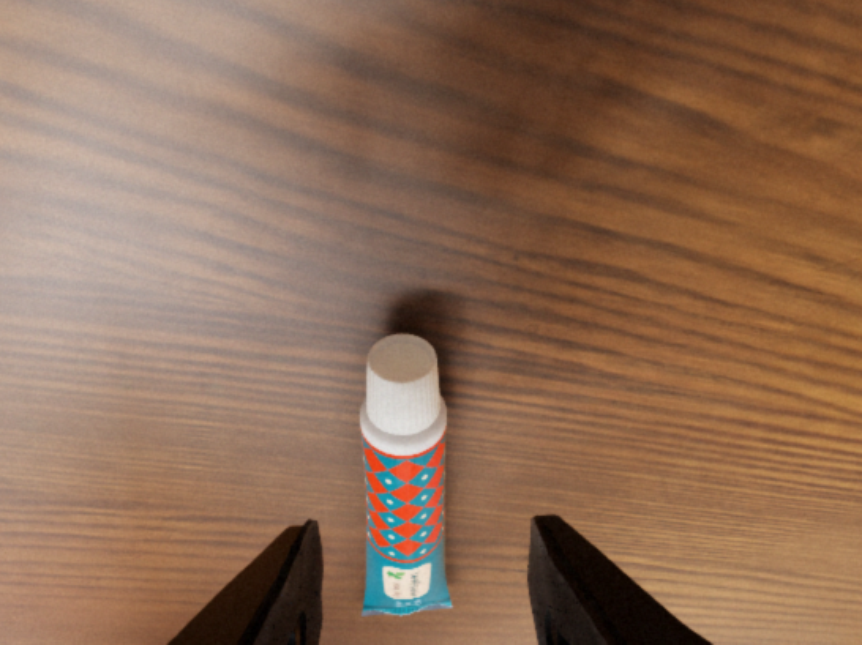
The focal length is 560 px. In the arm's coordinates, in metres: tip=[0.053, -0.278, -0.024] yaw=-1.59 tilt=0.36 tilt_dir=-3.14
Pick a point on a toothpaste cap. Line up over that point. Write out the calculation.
Toothpaste cap: at (409, 365)
Going straight down, the gripper lands at: (413, 315)
Error right in the picture: about -0.002 m
Error up in the picture: about -0.004 m
Picture right, in the arm's axes = (cos(yaw), sin(yaw)) = (cos(-1.59), sin(-1.59)) = (-0.019, -1.000)
Picture up, in the arm's axes = (-sin(yaw), cos(yaw)) = (1.000, -0.019)
Move = error right * picture right + error up * picture up = -0.002 * (-0.019, -1.000) + (-0.004) * (1.000, -0.019) = (-0.004, 0.002) m
Target = tip + move = (0.053, -0.278) + (-0.004, 0.002) = (0.049, -0.276) m
Distance to move = sqrt((-0.004)^2 + 0.002^2) = 0.004 m
Lined up to begin with (within 0.02 m)? 0.004 < 0.02, so yes
